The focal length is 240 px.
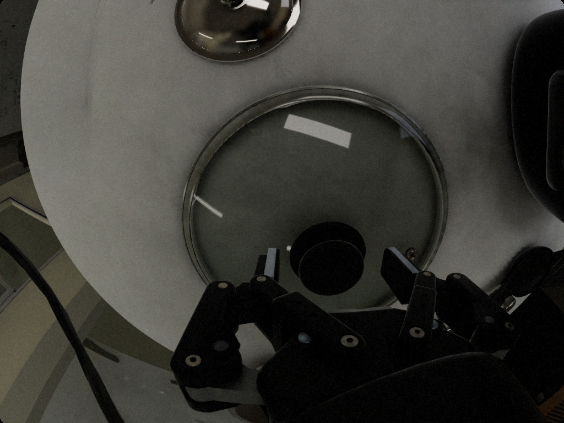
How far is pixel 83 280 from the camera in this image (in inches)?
20.37

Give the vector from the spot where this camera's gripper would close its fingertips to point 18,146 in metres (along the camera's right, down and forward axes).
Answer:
(-1.583, -0.417, 0.592)

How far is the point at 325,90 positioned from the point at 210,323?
0.15m

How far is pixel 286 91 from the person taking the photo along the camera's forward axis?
0.15 meters

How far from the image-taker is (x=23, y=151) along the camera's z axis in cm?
81.5

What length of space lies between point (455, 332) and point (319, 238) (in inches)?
4.35

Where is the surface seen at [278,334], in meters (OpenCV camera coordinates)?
(-0.002, 0.053, 0.095)

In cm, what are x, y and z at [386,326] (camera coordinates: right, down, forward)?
(4.1, 4.5, 8.2)

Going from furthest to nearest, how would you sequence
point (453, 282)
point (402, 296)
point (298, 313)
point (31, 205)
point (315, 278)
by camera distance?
point (31, 205) > point (315, 278) > point (402, 296) > point (453, 282) > point (298, 313)

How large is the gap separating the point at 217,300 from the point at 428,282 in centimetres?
10.4

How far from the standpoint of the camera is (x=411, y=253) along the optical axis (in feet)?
0.63

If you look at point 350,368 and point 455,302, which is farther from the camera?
point 455,302

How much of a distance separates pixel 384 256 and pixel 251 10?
197 millimetres

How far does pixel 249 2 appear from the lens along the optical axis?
120 millimetres

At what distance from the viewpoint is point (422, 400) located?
28 mm

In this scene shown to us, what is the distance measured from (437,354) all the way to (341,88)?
16.3 centimetres

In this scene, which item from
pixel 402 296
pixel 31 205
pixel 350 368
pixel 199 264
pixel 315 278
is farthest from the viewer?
pixel 31 205

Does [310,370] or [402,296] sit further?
[402,296]

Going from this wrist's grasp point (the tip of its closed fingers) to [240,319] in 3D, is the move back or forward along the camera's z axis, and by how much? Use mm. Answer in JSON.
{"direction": "back", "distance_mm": 60}

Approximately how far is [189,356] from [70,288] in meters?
0.72

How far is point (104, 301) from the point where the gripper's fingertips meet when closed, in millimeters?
668

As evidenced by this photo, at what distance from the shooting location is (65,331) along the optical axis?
0.06 metres

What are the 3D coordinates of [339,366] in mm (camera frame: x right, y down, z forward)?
(18, 49, 64)

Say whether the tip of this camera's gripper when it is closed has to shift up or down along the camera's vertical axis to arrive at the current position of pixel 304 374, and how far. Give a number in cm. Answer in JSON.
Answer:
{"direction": "down", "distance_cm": 1.6}

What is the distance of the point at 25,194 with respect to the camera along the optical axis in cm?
67.1

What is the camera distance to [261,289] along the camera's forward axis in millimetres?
105
